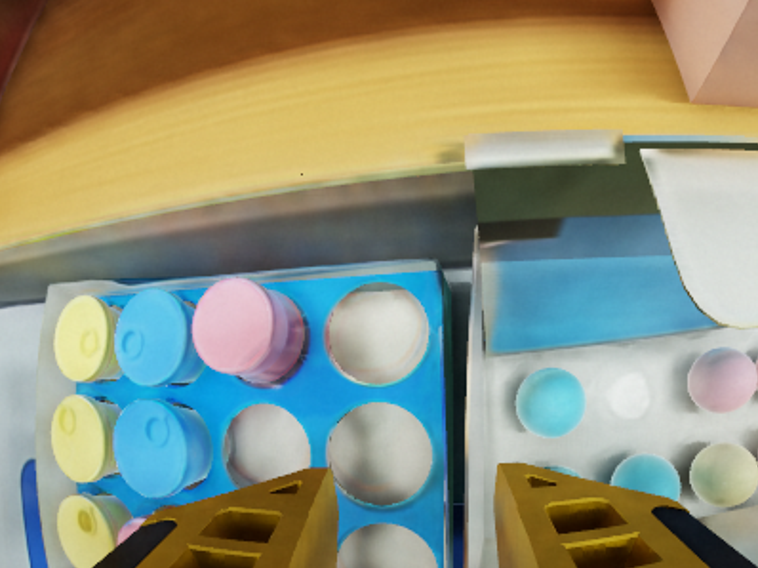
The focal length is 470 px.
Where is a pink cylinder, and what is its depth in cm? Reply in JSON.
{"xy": [271, 330], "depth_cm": 18.5}
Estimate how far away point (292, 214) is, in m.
0.16
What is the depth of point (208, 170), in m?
0.13
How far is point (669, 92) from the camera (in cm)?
11.5
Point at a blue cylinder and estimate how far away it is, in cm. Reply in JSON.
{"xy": [139, 336], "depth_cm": 20.1}
